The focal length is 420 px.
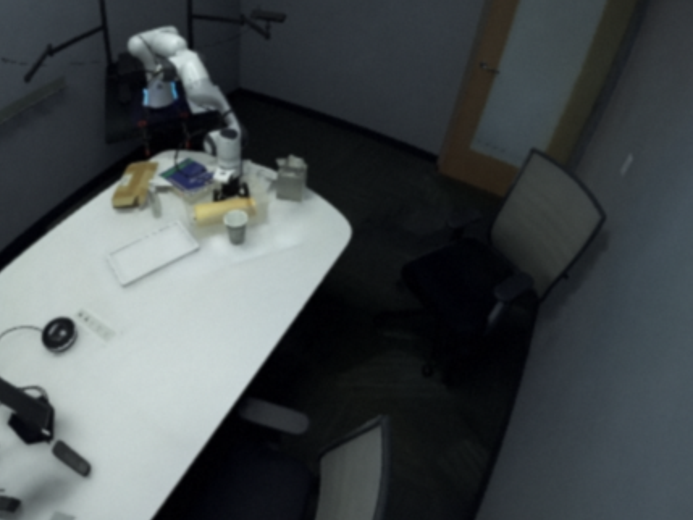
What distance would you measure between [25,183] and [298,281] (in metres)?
2.06

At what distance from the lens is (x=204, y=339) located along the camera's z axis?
49.74 inches

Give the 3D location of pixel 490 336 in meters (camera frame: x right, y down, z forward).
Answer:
(0.837, 0.439, 2.334)

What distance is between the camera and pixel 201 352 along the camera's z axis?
48.43 inches

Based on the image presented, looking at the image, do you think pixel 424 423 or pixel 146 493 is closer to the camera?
pixel 146 493

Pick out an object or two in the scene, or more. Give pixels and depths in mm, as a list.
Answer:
- clear plastic bin [207, 225]: 1520 mm
- black electronics [31, 419]: 881 mm
- grey tissue box [289, 173]: 1700 mm
- white rectangular slab [163, 249]: 1483 mm

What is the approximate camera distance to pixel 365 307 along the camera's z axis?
235.8cm

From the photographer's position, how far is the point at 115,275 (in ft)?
4.52

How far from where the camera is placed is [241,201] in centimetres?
160.0

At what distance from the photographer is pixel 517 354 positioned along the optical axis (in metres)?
2.27

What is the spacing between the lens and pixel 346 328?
7.355 ft

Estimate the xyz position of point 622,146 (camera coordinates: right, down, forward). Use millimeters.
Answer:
(1469, -614, 1868)

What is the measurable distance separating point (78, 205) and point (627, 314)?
10.617ft

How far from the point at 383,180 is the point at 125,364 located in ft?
8.13

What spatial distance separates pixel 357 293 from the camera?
7.947 ft

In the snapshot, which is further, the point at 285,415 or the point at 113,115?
the point at 113,115

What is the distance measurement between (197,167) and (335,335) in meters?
1.10

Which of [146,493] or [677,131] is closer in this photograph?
[146,493]
